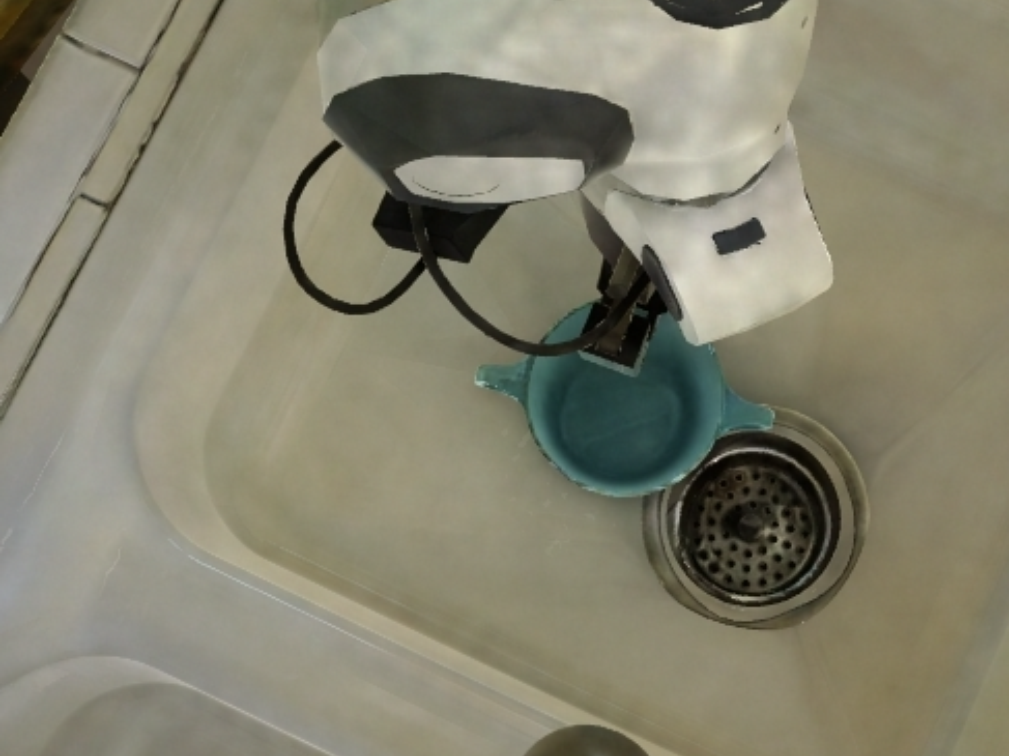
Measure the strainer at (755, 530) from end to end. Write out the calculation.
Physical span ≈ 6.8 cm
Endpoints: (686, 530), (815, 530)
Apparent span = 815 − 686 = 129 px
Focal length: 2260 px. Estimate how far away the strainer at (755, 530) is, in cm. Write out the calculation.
Distance = focal length × physical span / apparent span = 2260 × 6.8 / 129 = 119.1 cm
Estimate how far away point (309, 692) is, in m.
0.95
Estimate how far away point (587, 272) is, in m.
1.17
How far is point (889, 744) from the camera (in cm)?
111.8
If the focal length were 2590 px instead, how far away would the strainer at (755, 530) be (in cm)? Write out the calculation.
Distance = focal length × physical span / apparent span = 2590 × 6.8 / 129 = 136.5 cm
